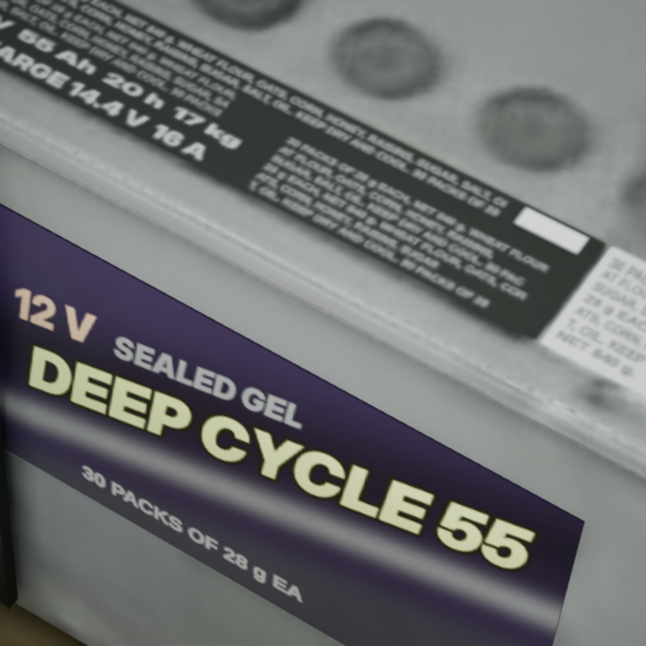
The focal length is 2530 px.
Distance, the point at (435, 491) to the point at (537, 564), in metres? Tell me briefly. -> About 0.027 meters.
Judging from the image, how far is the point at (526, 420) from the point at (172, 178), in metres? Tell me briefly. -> Somewhere around 0.090 meters.
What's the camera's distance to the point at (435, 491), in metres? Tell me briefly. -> The camera is 0.546 meters from the point at (435, 491).
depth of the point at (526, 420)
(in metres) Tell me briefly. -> The camera is 0.511 meters from the point at (526, 420).
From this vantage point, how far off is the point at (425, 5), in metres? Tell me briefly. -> Maybe 0.567 meters.
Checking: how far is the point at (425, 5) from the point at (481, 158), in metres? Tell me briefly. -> They're about 0.047 meters apart.
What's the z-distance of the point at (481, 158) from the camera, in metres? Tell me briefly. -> Its depth is about 0.538 meters.
